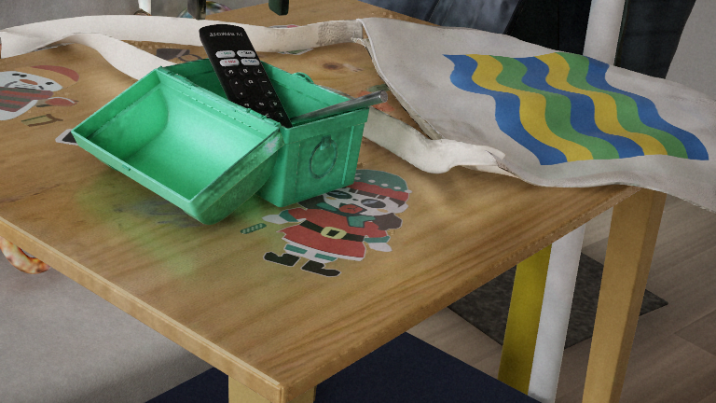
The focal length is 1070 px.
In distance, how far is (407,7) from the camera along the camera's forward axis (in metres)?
1.366

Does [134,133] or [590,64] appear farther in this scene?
[590,64]

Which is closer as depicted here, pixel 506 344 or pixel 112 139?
pixel 112 139

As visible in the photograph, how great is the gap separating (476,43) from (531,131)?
0.220 meters

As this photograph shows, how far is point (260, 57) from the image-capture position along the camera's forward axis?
3.246 feet

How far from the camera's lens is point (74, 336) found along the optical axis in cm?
146.7

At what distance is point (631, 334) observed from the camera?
1037 millimetres

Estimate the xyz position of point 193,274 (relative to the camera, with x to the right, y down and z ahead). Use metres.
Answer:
(-0.096, 0.042, 0.619)

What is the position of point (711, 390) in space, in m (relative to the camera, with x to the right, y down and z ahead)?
(0.745, 0.397, 2.244)

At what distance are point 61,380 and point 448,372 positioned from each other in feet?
1.710

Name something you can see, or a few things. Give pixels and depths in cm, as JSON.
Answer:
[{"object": "green box", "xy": [228, 161], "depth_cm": 71.9}, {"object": "white tote bag", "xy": [470, 71], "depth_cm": 98.6}, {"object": "silver spoon", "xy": [322, 113], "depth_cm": 74.1}]

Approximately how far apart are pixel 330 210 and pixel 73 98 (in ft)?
0.883

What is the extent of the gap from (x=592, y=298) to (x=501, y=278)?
0.220 meters

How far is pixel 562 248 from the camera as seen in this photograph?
1.374 meters

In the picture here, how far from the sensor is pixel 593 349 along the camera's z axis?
3.434 feet

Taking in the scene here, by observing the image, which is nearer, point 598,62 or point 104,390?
point 598,62

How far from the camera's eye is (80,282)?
2.031 feet

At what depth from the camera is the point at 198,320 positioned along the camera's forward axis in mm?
576
